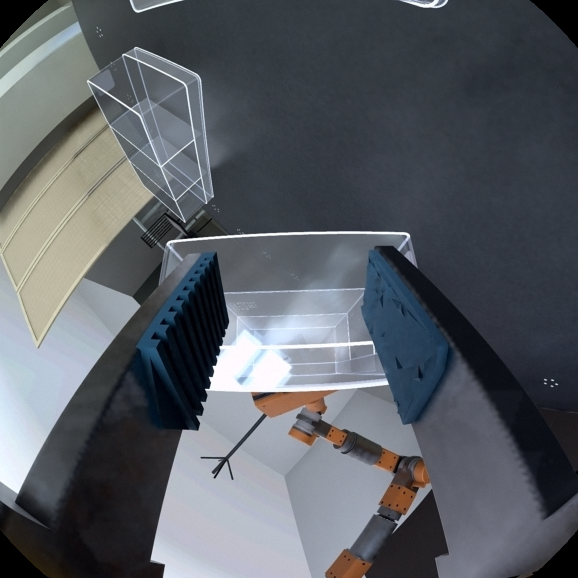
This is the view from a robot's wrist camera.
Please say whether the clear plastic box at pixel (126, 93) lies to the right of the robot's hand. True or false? False
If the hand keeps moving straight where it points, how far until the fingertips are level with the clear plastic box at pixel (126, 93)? Looks like 11.3 cm.
